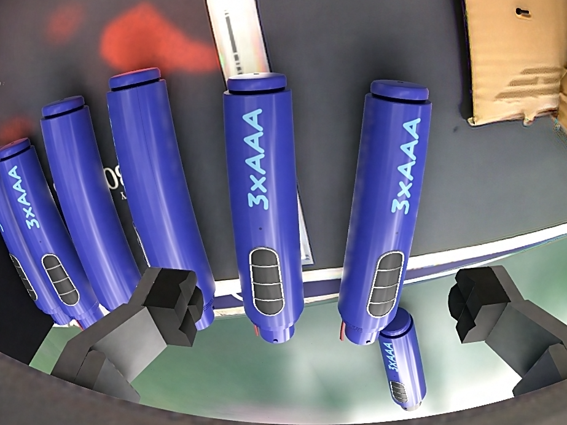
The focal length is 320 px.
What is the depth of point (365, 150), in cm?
14.6
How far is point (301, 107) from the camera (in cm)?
16.1
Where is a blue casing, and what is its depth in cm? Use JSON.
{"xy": [257, 199], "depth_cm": 14.6}
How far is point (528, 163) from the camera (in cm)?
17.4
